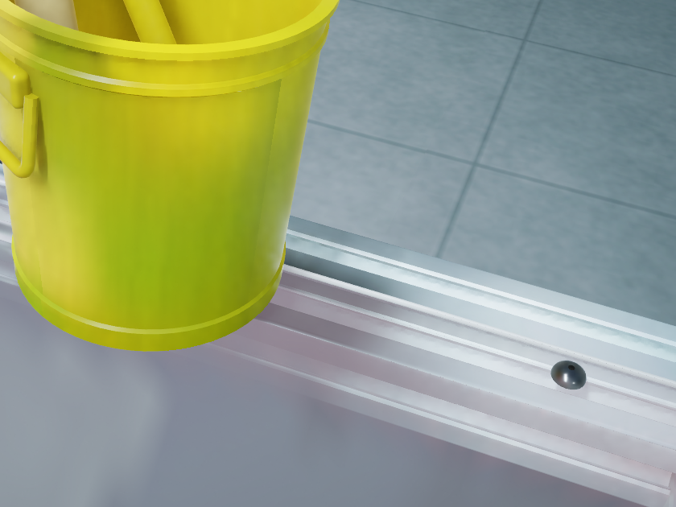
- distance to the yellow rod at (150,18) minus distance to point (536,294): -5.5 cm
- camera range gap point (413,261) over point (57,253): 7.6 cm
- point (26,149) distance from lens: 23.7 cm
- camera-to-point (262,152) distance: 25.3 cm
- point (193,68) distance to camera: 22.1 cm
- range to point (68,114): 23.1 cm
